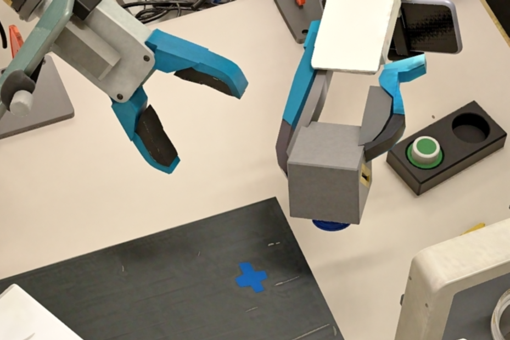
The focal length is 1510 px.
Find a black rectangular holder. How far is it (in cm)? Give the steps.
Location: (463, 144)
Endpoints: (398, 174), (493, 119)
Size in pixels = √((493 - 398)² + (174 - 119)²) = 110 px
Real size ≈ 13.9 cm
Distance = focal length · real size / size in pixels = 1510 · 13.9 / 110 = 190.8 cm
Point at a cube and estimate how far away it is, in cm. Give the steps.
Location: (335, 194)
Endpoints: (324, 220), (334, 123)
Size in pixels = √((334 - 324)² + (220 - 123)²) = 98 px
Real size ≈ 9.7 cm
Distance = focal length · real size / size in pixels = 1510 · 9.7 / 98 = 149.5 cm
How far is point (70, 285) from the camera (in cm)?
152.6
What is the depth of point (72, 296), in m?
1.52
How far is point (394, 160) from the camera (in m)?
1.80
